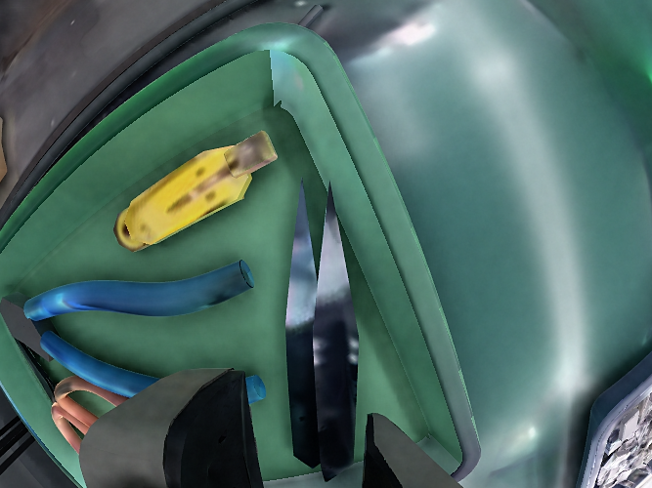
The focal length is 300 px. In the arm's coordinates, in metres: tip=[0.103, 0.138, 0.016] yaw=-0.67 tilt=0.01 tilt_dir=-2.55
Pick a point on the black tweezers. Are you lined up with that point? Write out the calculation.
Black tweezers: pixel (323, 424)
Going straight down, the gripper lands at: (318, 393)
Offset right in the picture ~ 0.001 m
Offset up in the picture ~ -0.014 m
Picture right, in the arm's axes = (cos(yaw), sin(yaw)) = (cos(-0.67), sin(-0.67)) = (0.784, -0.621)
Picture up, in the arm's axes = (-sin(yaw), cos(yaw)) = (0.621, 0.784)
Move = offset right * picture right + offset up * picture up = 0.001 * (0.784, -0.621) + (-0.014) * (0.621, 0.784) = (-0.008, -0.012) m
Goal = tip + move = (0.103, 0.138) + (-0.008, -0.012) = (0.095, 0.126) m
Distance to move = sqrt((-0.008)**2 + (-0.012)**2) = 0.014 m
Lined up (within 0.02 m)? 0.014 < 0.02, so yes
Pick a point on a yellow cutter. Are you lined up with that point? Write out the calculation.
Yellow cutter: pixel (213, 173)
Going straight down, the gripper lands at: (318, 393)
Offset right in the picture ~ -0.026 m
Offset up in the picture ~ 0.067 m
Picture right, in the arm's axes = (cos(yaw), sin(yaw)) = (cos(-0.67), sin(-0.67)) = (0.784, -0.621)
Picture up, in the arm's axes = (-sin(yaw), cos(yaw)) = (0.621, 0.784)
Move = offset right * picture right + offset up * picture up = -0.026 * (0.784, -0.621) + 0.067 * (0.621, 0.784) = (0.021, 0.069) m
Goal = tip + move = (0.103, 0.138) + (0.021, 0.069) = (0.124, 0.207) m
Distance to move = sqrt(0.021**2 + 0.069**2) = 0.072 m
Lined up (within 0.02 m)? 0.072 >= 0.02, so no
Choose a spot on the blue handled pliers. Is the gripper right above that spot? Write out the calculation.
Blue handled pliers: pixel (23, 317)
Going straight down, the gripper lands at: (318, 393)
Offset right in the picture ~ -0.135 m
Offset up in the picture ~ 0.016 m
Picture right, in the arm's axes = (cos(yaw), sin(yaw)) = (cos(-0.67), sin(-0.67)) = (0.784, -0.621)
Picture up, in the arm's axes = (-sin(yaw), cos(yaw)) = (0.621, 0.784)
Move = offset right * picture right + offset up * picture up = -0.135 * (0.784, -0.621) + 0.016 * (0.621, 0.784) = (-0.096, 0.096) m
Goal = tip + move = (0.103, 0.138) + (-0.096, 0.096) = (0.007, 0.234) m
Distance to move = sqrt((-0.096)**2 + 0.096**2) = 0.136 m
Lined up (within 0.02 m)? 0.136 >= 0.02, so no
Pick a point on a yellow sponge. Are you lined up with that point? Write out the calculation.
Yellow sponge: pixel (1, 173)
Going straight down, the gripper lands at: (318, 393)
Offset right in the picture ~ -0.146 m
Offset up in the picture ~ 0.081 m
Picture right, in the arm's axes = (cos(yaw), sin(yaw)) = (cos(-0.67), sin(-0.67)) = (0.784, -0.621)
Picture up, in the arm's axes = (-sin(yaw), cos(yaw)) = (0.621, 0.784)
Move = offset right * picture right + offset up * picture up = -0.146 * (0.784, -0.621) + 0.081 * (0.621, 0.784) = (-0.064, 0.154) m
Goal = tip + move = (0.103, 0.138) + (-0.064, 0.154) = (0.039, 0.292) m
Distance to move = sqrt((-0.064)**2 + 0.154**2) = 0.167 m
Lined up (within 0.02 m)? 0.167 >= 0.02, so no
